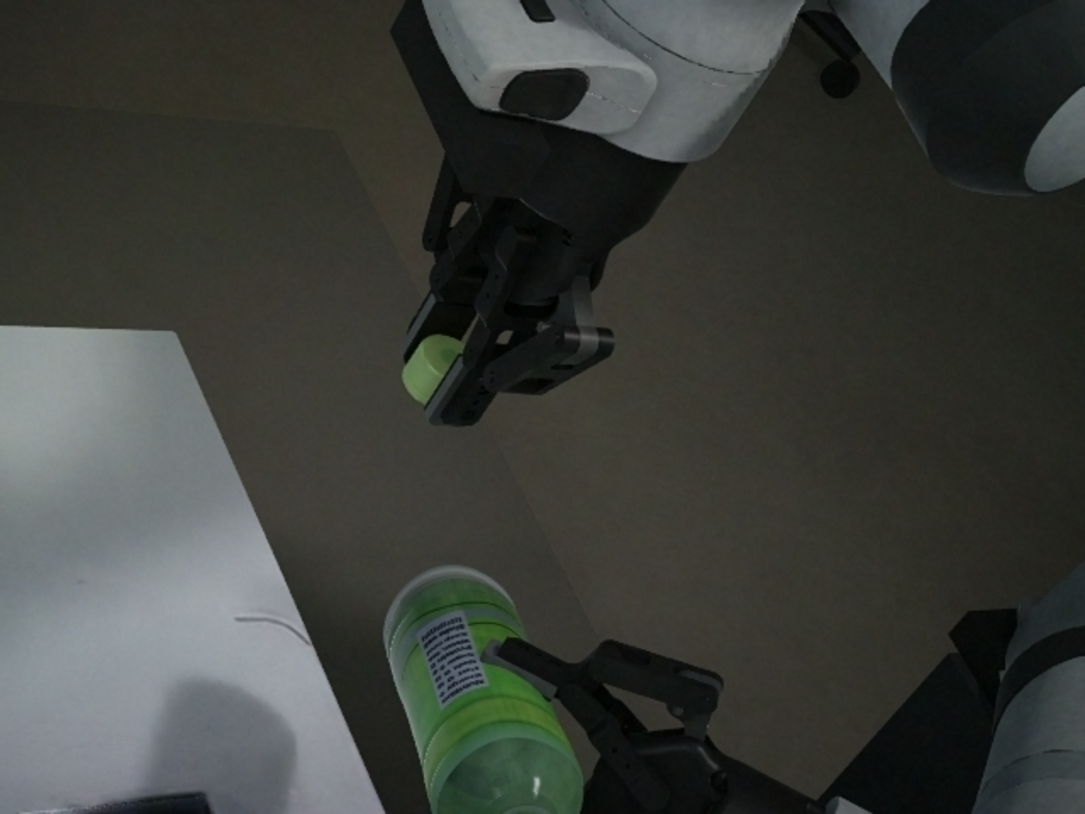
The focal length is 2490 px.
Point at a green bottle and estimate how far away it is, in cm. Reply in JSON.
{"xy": [467, 726], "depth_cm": 107.1}
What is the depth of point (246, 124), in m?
3.019
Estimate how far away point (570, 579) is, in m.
2.713
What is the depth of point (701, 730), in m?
1.110
